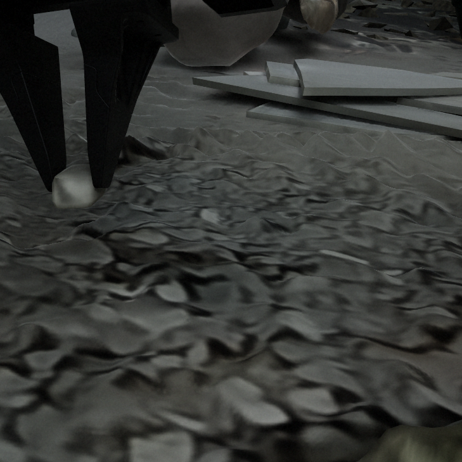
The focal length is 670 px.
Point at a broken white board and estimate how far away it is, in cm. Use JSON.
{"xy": [404, 82], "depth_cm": 78.9}
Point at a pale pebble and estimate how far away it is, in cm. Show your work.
Position in the image: (66, 194)
Opposite edges: (53, 204), (91, 177)
Size in pixels = sqrt((91 - 53)**2 + (204 - 177)**2) = 47 px
Real size ~ 2.1 cm
Distance = focal length * real size / size in pixels = 670 * 2.1 / 47 = 29.9 cm
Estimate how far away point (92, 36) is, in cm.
26.7
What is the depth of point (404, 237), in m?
0.422
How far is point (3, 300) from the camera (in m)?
0.319
